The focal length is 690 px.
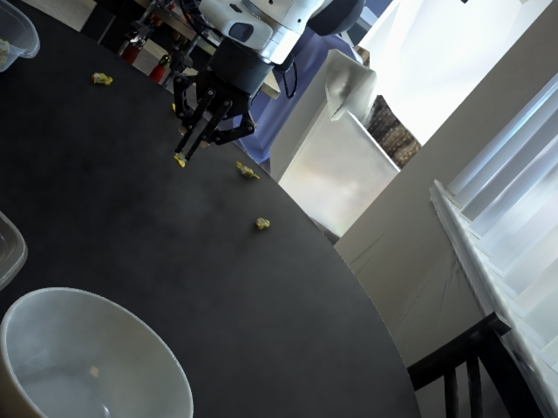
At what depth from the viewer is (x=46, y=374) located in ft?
1.841

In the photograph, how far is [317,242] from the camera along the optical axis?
1255 millimetres

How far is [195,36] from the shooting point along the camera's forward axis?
4.615 ft

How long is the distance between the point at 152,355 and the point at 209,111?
0.433 meters

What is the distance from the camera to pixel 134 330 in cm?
58.0

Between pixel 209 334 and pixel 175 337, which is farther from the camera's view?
pixel 209 334

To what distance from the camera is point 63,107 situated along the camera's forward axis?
0.986 metres

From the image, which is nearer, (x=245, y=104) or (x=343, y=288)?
(x=245, y=104)

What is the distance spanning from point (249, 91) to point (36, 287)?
1.282 ft

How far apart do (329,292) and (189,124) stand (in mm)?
365

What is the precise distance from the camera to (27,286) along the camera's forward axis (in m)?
0.642

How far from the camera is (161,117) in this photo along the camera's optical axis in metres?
1.220

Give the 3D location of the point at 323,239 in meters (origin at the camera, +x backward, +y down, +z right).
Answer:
(-1.288, 0.058, 0.084)

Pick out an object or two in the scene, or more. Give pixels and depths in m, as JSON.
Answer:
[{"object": "black chair", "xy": [481, 340], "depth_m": 1.107}]

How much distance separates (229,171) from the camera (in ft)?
4.049

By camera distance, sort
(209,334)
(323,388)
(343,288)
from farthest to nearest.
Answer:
(343,288) > (323,388) > (209,334)

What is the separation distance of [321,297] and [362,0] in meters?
0.444

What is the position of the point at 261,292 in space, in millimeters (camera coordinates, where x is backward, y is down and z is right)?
(-950, 114, -25)
